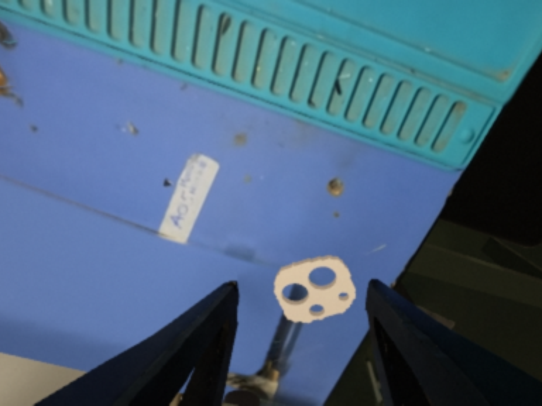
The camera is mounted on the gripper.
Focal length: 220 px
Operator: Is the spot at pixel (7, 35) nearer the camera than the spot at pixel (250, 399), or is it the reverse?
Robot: the spot at pixel (7, 35)
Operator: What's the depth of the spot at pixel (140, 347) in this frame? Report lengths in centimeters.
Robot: 5.5 cm
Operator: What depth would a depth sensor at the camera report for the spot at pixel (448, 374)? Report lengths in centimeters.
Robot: 3.6 cm
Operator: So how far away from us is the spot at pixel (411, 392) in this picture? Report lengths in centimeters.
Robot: 6.0 cm
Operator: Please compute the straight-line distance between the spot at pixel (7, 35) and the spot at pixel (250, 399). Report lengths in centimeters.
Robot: 18.4 cm
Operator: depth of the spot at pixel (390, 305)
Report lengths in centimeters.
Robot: 6.1 cm
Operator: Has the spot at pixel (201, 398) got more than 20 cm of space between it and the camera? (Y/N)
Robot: N
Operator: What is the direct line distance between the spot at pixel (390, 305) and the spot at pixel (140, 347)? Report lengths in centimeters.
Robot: 6.6 cm
